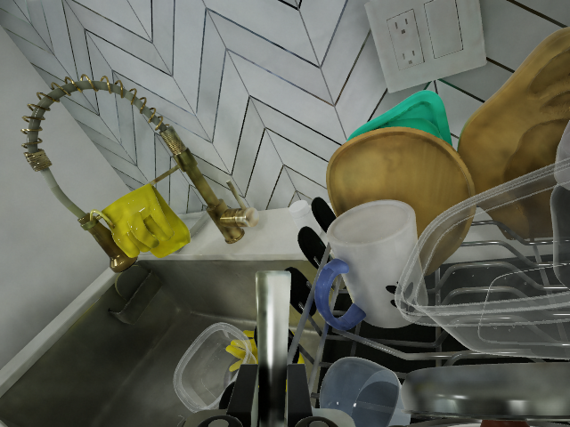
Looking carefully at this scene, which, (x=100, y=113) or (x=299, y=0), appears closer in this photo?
(x=299, y=0)

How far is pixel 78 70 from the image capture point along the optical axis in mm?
739

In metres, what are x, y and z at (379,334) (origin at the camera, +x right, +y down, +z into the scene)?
(0.110, 0.142, 0.379)

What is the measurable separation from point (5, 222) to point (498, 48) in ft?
3.20

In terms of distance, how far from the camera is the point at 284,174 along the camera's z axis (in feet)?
2.23

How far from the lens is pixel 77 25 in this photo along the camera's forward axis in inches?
25.87

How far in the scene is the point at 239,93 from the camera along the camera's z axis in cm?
59.9

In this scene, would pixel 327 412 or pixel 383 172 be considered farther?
pixel 383 172

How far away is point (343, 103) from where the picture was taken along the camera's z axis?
52.8cm

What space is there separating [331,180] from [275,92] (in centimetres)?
28.6

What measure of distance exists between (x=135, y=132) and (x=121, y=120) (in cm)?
4.3

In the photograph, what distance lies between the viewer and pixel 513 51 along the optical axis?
1.300ft

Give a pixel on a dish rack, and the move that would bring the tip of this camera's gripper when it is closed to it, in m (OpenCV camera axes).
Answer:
(313, 243), offset (0.037, -0.034, 0.251)

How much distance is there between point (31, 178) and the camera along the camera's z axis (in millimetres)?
776

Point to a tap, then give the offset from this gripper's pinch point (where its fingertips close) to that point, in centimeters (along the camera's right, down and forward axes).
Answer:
[181, 157], offset (-19.2, -17.5, 49.0)

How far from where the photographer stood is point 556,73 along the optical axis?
0.23m

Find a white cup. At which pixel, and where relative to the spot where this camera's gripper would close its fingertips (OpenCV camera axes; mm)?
[360, 239], offset (72, -45, 165)

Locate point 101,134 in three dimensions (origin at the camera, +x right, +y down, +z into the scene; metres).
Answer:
(-0.486, -0.208, 0.859)

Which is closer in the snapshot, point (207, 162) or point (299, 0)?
point (299, 0)

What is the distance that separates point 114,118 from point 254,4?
0.49 m
